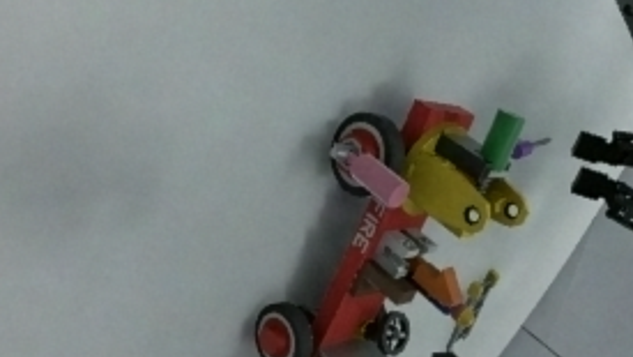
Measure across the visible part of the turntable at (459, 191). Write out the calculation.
True span ~ 4.4 cm
Edges: (433, 218), (491, 161)
Span in the image = sqrt((491 - 433)**2 + (218 - 161)**2) = 81 px
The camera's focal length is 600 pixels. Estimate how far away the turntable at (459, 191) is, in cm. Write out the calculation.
Distance = focal length * true span / span in the image = 600 * 4.4 / 81 = 32.6 cm
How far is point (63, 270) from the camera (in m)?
0.288
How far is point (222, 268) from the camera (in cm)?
35.5
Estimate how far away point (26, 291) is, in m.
0.281
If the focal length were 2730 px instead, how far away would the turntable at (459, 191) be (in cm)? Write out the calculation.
Distance = focal length * true span / span in the image = 2730 * 4.4 / 81 = 148.3 cm
